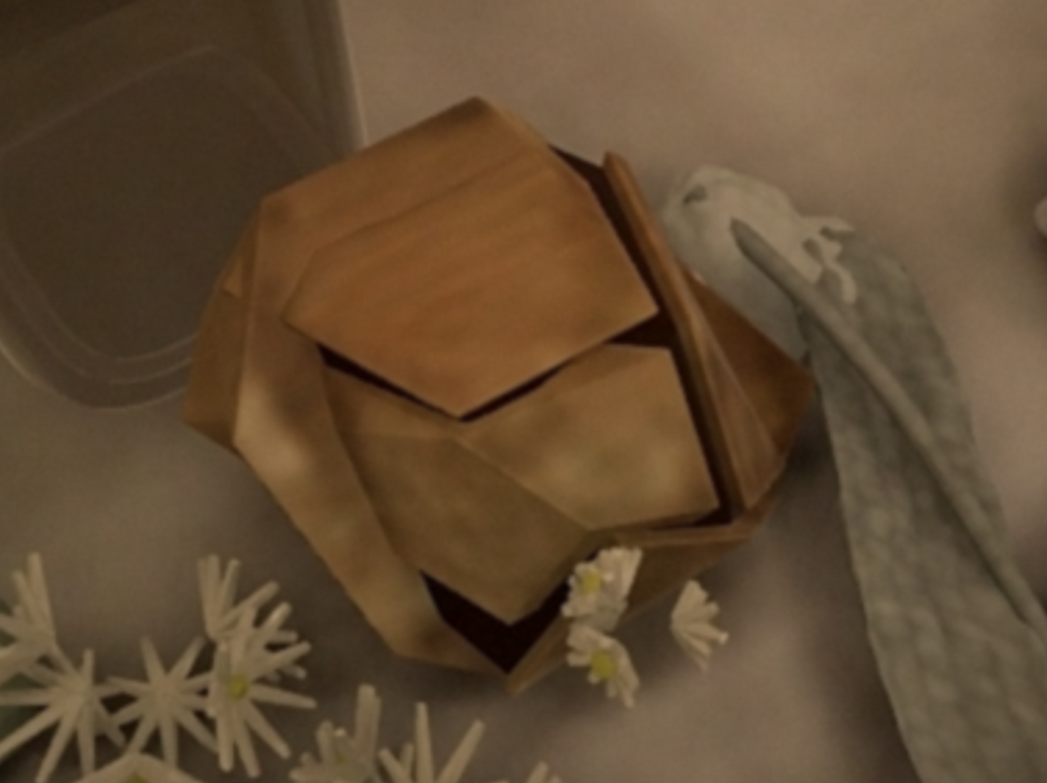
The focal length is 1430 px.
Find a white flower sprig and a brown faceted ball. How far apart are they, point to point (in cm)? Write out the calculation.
White flower sprig: at (37, 623), depth ≈ 16.3 cm
Brown faceted ball: at (440, 440), depth ≈ 14.3 cm
Difference in the image plane ≈ 5.2 cm
Depth difference = 16.3 − 14.3 = 2.0 cm
Straight-line distance = √(difference in the image plane² + depth difference²) = √(5.2² + 2.0²) = 5.6 cm
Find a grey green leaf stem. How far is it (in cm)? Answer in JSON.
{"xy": [926, 601], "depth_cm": 17.2}
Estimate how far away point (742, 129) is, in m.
0.218
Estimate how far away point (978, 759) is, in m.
0.165
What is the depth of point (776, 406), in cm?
17.7
